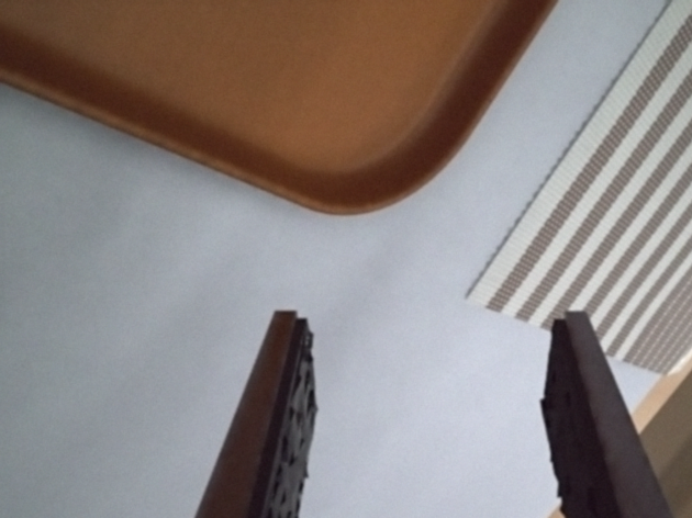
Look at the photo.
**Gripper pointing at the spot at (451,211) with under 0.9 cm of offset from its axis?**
Nope

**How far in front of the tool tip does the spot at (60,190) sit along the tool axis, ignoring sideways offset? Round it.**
3 cm.

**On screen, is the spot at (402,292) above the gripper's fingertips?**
Yep.

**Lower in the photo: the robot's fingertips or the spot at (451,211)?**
In the photo, the robot's fingertips appear lower than the spot at (451,211).

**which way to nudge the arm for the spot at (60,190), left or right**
For the spot at (60,190), it's left.

